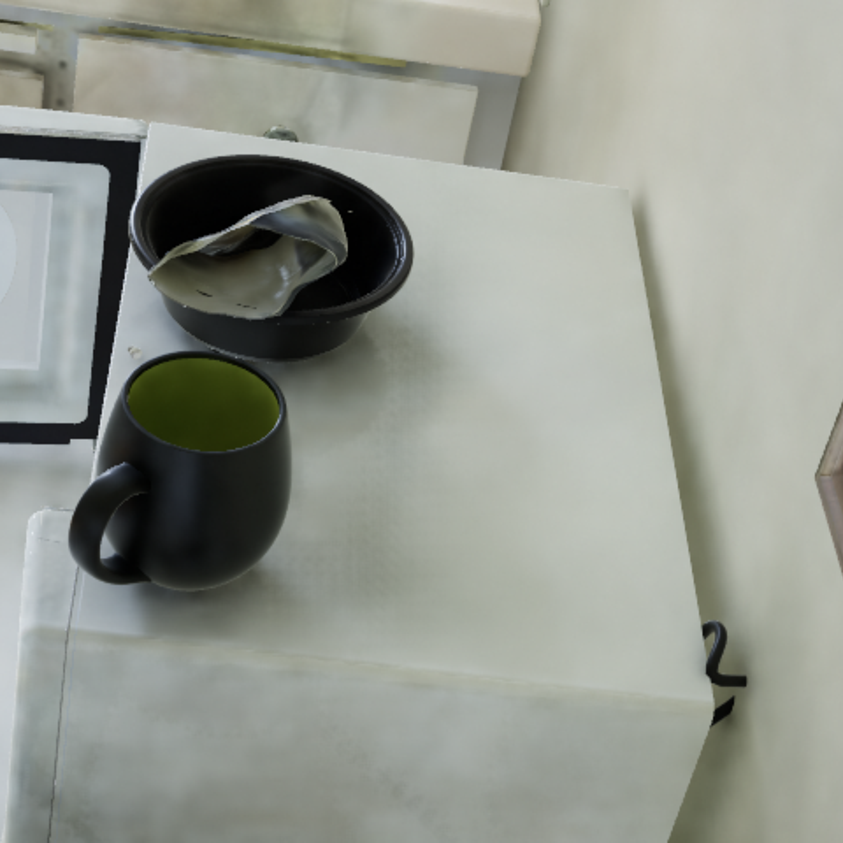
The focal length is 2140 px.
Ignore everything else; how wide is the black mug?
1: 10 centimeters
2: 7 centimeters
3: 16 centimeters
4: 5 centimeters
1
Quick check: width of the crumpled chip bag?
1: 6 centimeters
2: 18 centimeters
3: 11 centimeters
1
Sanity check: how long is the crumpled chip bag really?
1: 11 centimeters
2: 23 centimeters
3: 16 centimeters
1
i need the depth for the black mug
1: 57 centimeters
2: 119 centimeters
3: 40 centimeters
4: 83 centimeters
2
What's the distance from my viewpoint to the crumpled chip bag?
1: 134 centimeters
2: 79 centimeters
1
